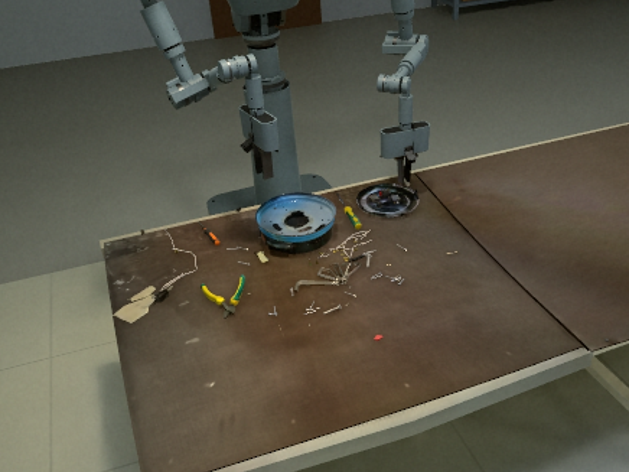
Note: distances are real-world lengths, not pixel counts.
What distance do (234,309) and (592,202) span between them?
1162 millimetres

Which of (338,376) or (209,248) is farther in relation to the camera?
(209,248)

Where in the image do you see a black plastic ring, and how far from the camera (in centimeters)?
[269, 241], 195.7 centimeters

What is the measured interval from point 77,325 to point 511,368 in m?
1.80

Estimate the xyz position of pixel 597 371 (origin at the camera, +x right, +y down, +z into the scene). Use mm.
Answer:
(873, 417, 2072)

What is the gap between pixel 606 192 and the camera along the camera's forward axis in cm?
214.4

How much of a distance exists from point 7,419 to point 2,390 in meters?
0.16

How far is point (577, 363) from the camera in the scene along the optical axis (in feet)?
5.02

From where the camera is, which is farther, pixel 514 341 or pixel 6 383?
pixel 6 383

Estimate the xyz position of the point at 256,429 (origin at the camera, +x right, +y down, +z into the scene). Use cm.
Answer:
(-12.2, 40.5, 141.3)

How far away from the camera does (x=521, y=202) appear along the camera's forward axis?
2.12 meters

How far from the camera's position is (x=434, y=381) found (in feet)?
4.90

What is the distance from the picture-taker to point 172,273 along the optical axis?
6.292 feet

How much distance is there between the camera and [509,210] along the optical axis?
82.42 inches

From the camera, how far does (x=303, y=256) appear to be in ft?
6.43

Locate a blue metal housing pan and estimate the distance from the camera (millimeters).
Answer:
(293, 202), 2114 millimeters

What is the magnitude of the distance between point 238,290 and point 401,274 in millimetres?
446

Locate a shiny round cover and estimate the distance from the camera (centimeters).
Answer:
(406, 202), 216.2 centimeters

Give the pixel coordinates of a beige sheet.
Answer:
[134,312]

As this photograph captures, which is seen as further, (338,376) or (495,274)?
(495,274)

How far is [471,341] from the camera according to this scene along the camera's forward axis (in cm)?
160.2
